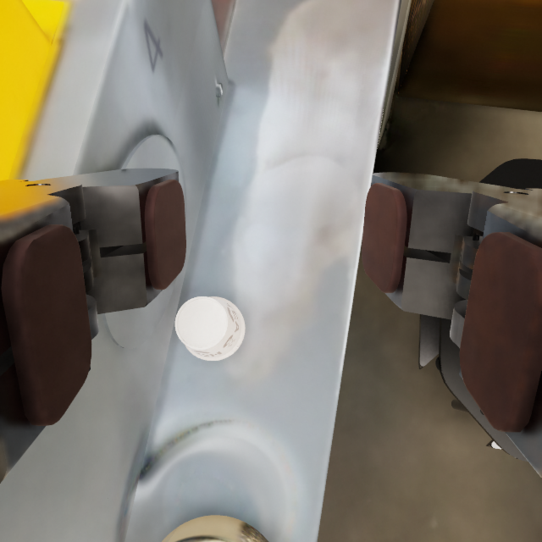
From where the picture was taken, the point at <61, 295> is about 70 mm away.
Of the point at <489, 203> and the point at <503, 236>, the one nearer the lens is the point at <503, 236>.
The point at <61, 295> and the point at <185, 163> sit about 242 mm from each other.
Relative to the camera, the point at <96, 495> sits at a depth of 240 mm.
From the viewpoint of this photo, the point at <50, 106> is 172 mm away.
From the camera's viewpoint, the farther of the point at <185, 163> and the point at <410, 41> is the point at <410, 41>.
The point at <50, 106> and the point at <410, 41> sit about 1080 mm from each other.
